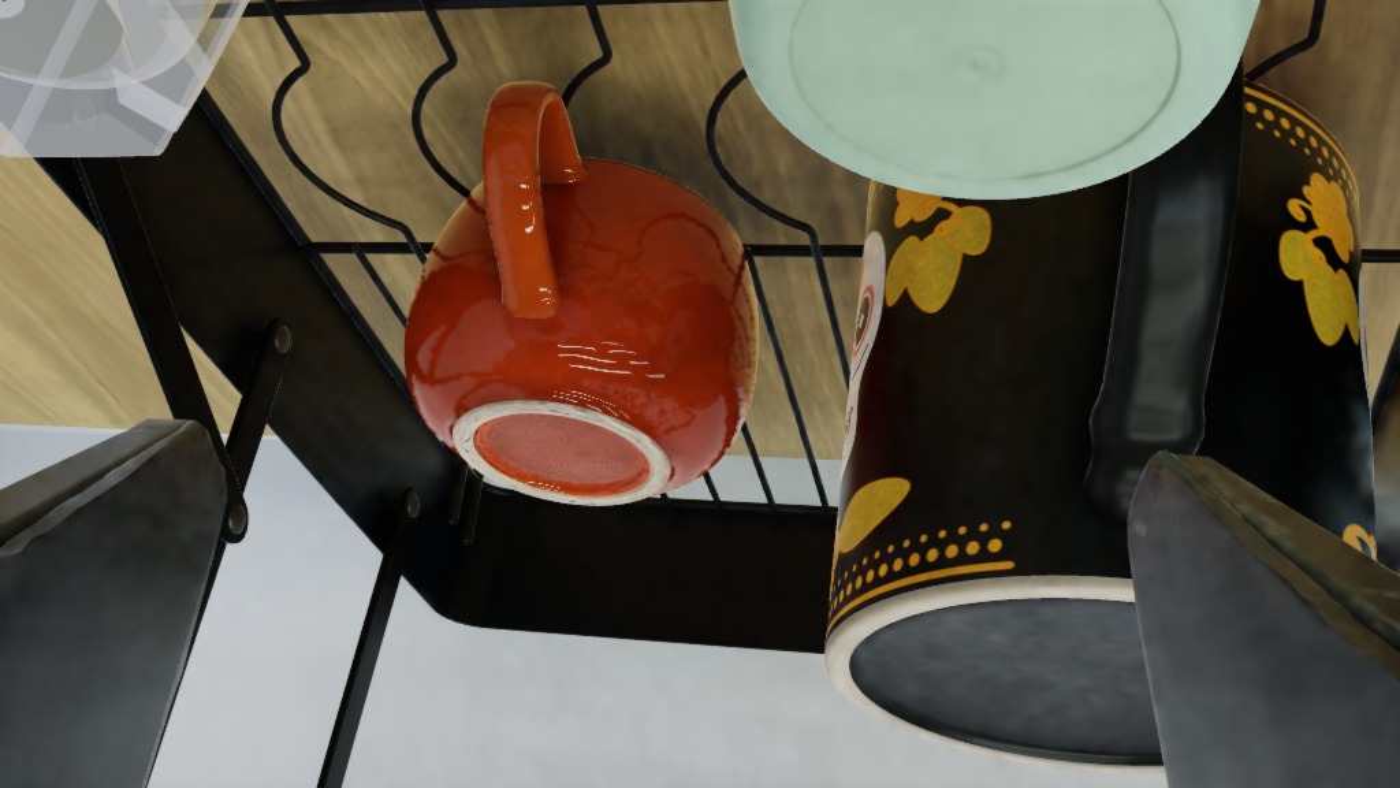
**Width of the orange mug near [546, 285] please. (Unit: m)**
0.080 metres

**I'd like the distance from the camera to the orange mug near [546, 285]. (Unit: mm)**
343 millimetres

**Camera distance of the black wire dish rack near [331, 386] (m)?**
0.453 metres

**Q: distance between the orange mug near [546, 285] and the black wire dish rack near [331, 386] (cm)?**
13.2 centimetres

